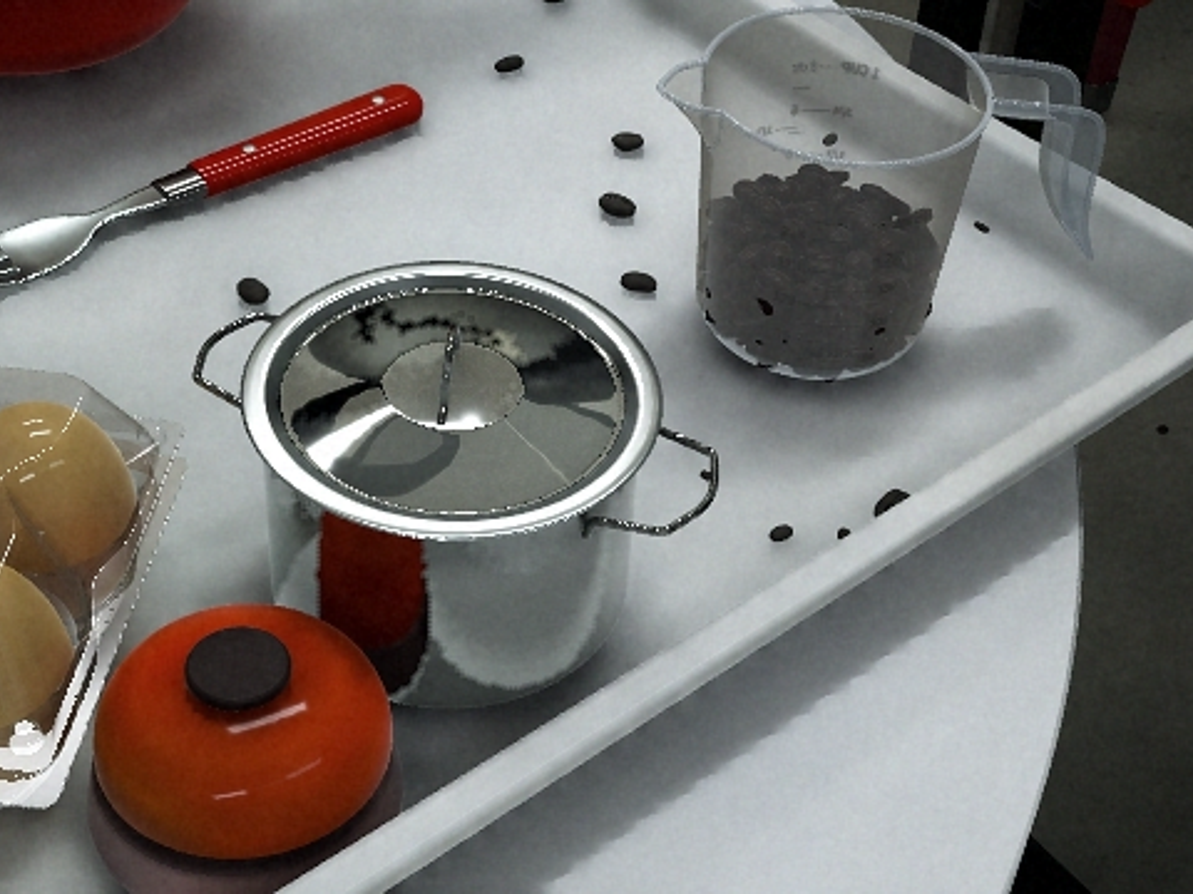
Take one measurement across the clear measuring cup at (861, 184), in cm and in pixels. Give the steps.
True size ≈ 11.8 cm
Endpoints: (698, 215), (1105, 138)
Size in pixels = sqrt((1105 - 698)^2 + (215 - 138)^2) = 414 px
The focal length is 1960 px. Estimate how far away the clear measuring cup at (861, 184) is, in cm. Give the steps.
Distance from the camera = focal length * true size / size in pixels = 1960 * 11.8 / 414 = 55.9 cm
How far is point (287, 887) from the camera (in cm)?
40.9
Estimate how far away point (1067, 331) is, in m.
0.609
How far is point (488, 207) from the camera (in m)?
0.639
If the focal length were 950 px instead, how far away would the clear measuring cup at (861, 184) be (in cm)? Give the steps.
Distance from the camera = focal length * true size / size in pixels = 950 * 11.8 / 414 = 27.1 cm
